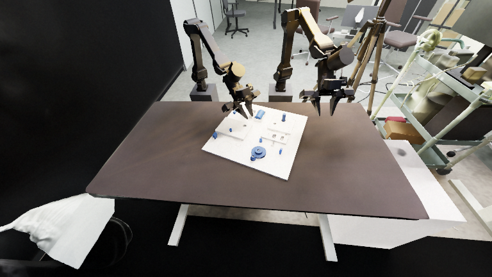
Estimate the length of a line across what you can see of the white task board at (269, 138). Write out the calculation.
Physical size ≈ 37.8 cm
Endpoints: (220, 123), (297, 148)
Size in pixels = √((297 - 220)² + (148 - 123)²) = 81 px
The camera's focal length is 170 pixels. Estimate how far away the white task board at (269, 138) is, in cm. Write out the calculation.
Distance from the camera = focal length × physical size / size in pixels = 170 × 37.8 / 81 = 79.3 cm
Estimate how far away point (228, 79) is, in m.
0.72
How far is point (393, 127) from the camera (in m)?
1.56
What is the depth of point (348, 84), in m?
1.03
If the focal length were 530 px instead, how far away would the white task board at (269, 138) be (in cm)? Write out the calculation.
Distance from the camera = focal length × physical size / size in pixels = 530 × 37.8 / 81 = 247.3 cm
